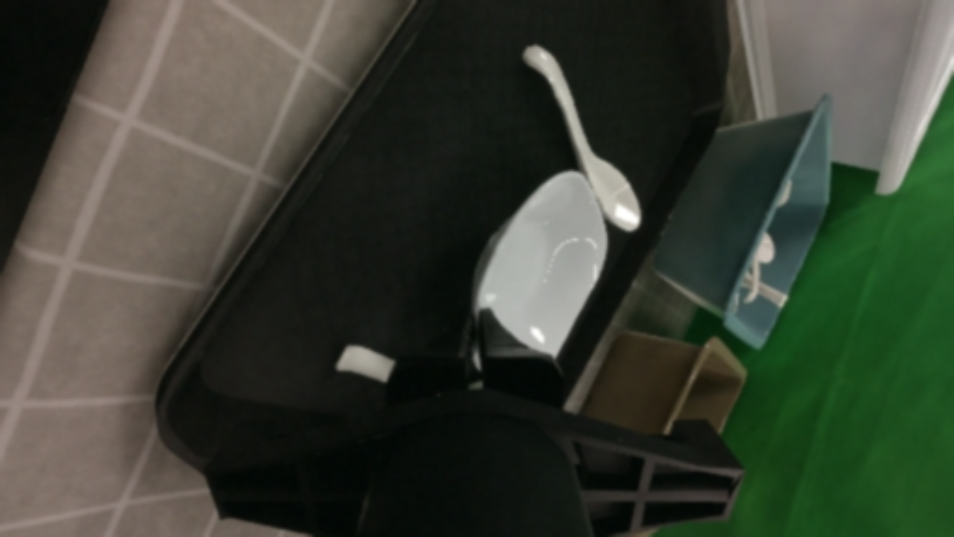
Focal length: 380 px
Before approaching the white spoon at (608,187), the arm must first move 10.3 cm right and 4.8 cm up.
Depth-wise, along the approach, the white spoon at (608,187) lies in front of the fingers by 13.4 cm.
